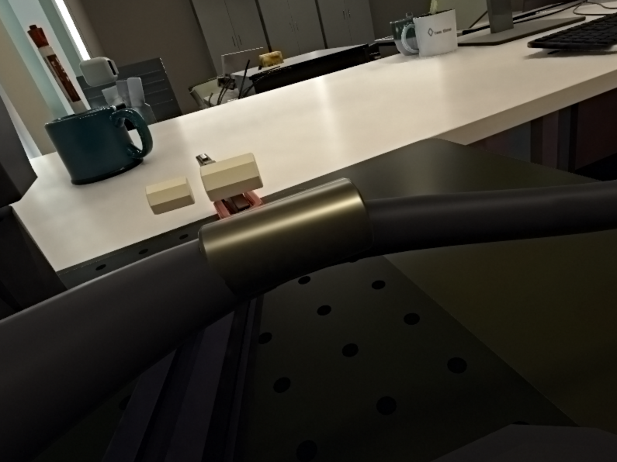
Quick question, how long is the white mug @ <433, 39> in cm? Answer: 13.4 centimetres.
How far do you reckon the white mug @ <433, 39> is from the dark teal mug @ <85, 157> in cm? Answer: 78.5 centimetres.
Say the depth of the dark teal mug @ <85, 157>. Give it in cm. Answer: 54.2 centimetres.
